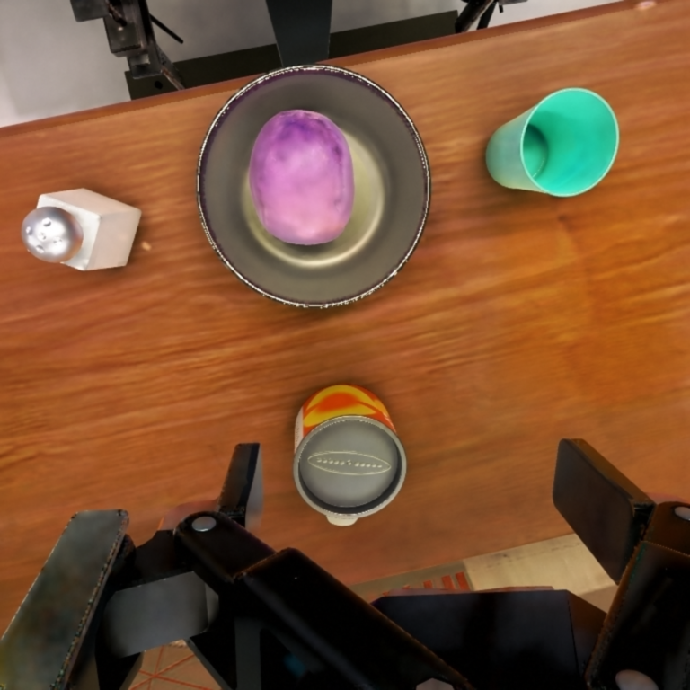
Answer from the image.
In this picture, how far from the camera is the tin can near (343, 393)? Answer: Approx. 331 mm.
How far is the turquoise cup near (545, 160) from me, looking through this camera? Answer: Approx. 321 mm.
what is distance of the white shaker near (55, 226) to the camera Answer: Approx. 237 mm.
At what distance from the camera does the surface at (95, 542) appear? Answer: Approx. 94 mm.
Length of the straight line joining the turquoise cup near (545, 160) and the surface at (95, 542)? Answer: Approx. 316 mm.
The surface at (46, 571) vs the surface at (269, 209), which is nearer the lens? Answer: The surface at (46, 571).
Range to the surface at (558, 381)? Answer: Approx. 362 mm.
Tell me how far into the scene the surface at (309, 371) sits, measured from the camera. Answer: Approx. 346 mm.
